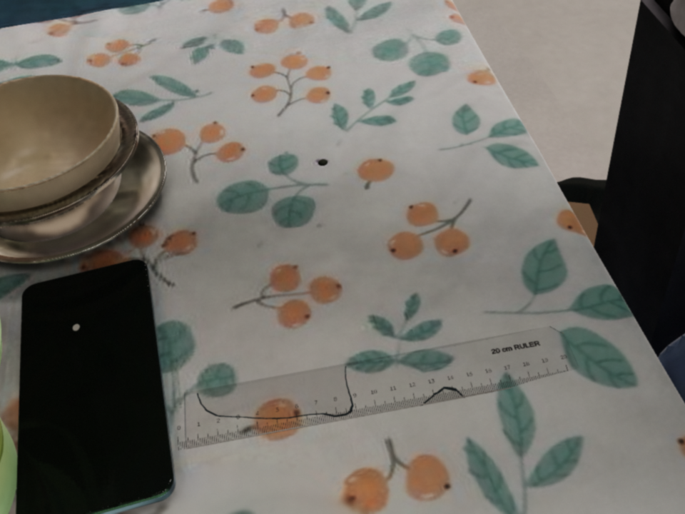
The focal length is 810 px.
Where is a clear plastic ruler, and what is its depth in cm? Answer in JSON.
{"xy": [262, 410], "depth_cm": 41.2}
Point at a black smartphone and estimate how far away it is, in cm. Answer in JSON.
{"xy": [66, 447], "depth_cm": 39.9}
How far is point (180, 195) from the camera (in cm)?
53.8
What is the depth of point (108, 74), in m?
0.647
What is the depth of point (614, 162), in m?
0.783
